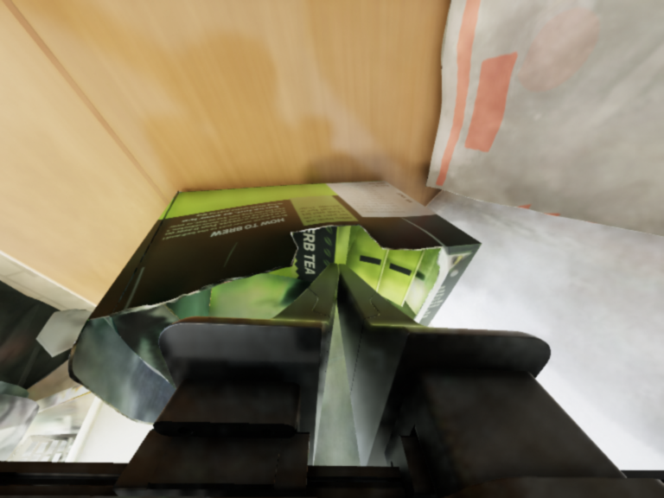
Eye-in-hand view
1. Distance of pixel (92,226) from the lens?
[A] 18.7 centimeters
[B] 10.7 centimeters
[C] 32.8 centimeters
B
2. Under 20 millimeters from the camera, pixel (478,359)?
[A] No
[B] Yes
A
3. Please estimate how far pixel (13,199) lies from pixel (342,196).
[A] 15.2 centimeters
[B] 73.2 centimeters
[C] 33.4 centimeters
A
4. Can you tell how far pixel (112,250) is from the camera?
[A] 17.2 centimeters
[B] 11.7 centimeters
B
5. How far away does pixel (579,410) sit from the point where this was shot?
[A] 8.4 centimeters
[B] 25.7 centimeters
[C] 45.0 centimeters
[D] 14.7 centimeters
A
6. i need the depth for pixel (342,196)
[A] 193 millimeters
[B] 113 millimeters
B
